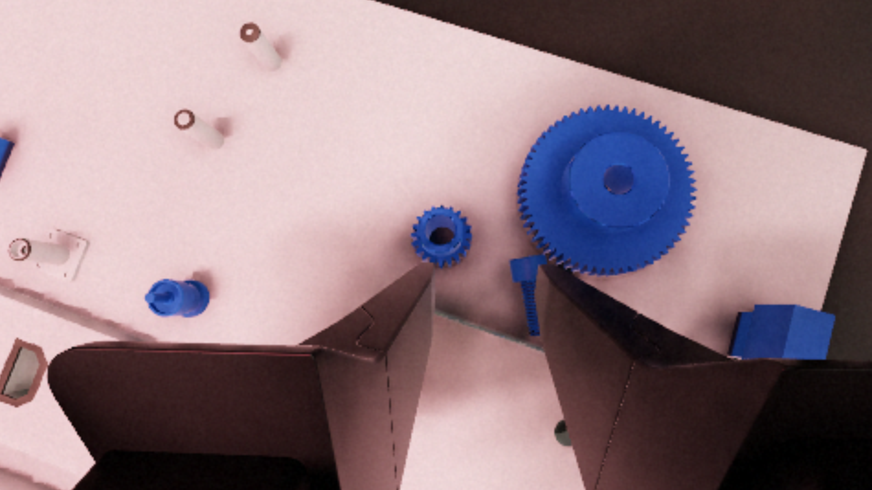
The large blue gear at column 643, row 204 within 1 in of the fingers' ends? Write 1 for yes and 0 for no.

0

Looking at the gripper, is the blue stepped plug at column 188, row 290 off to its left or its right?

left

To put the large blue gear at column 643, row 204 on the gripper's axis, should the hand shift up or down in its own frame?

up

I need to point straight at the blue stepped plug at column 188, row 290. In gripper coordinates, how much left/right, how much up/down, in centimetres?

left: 10.6, down: 1.9

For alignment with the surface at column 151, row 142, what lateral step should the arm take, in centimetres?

left: 13.4

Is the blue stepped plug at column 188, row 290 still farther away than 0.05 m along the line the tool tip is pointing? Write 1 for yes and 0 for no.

0

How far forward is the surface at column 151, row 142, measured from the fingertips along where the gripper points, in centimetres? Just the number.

6.6

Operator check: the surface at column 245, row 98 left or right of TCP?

left

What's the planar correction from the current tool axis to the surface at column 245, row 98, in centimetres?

left: 9.6, up: 4.1

